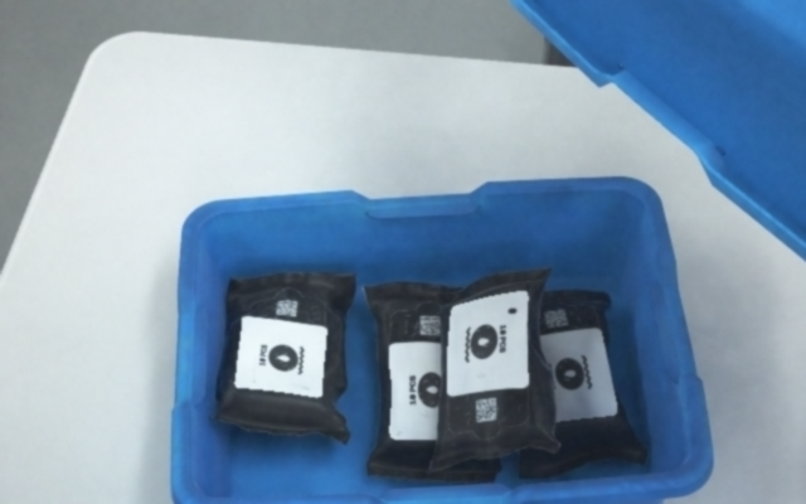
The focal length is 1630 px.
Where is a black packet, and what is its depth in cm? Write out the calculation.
Position in the image: (493, 410)
Edge pixels: (440, 372), (548, 367)
Size in pixels = √((548 − 440)² + (372 − 367)²) = 108 px
Physical size ≈ 6.8 cm
Distance from the camera = focal length × physical size / size in pixels = 1630 × 6.8 / 108 = 102.6 cm
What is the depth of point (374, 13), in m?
2.397
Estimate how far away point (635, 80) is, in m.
0.744
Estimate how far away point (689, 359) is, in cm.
100.7
